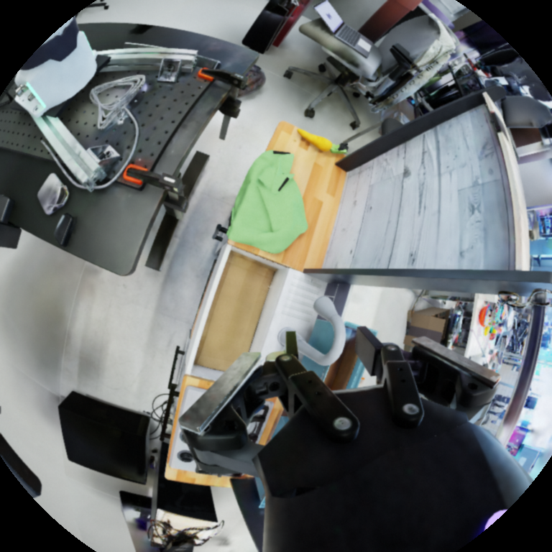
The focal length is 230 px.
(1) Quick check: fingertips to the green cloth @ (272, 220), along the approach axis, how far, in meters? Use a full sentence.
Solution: The axial distance from the jaws to the green cloth @ (272, 220) is 0.383 meters.
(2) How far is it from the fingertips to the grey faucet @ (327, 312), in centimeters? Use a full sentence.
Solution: Right now, the grey faucet @ (327, 312) is 23.9 centimeters from the gripper tips.
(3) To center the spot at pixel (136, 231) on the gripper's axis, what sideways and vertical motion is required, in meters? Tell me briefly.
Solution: The gripper should go 0.264 meters left and 0.093 meters up.
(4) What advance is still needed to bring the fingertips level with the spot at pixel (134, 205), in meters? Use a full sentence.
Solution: In the pointing direction, the distance still to close between the jaws and the spot at pixel (134, 205) is 0.165 meters.
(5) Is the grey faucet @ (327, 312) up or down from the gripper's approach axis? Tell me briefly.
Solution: Shift down.
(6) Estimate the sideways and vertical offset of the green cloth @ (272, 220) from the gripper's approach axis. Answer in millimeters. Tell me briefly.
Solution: It's 54 millimeters left and 116 millimeters up.
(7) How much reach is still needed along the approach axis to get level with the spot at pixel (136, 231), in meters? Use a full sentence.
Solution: Counting only the direction the gripper points, the spot at pixel (136, 231) is ahead of the jaw tips by 0.162 meters.
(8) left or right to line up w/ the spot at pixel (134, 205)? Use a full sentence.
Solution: In this image, the spot at pixel (134, 205) sits on the gripper's left.
